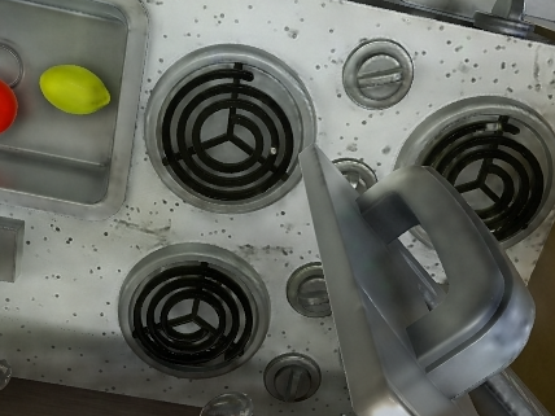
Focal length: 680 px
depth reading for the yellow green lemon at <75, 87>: 54.7 cm.
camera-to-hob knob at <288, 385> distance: 61.8 cm.
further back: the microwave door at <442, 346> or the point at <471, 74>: The point at <471, 74>.
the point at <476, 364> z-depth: 17.3 cm.
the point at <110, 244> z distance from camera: 57.3 cm.
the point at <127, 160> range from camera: 54.0 cm.
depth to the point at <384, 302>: 19.0 cm.
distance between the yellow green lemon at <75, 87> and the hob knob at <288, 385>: 32.1 cm.
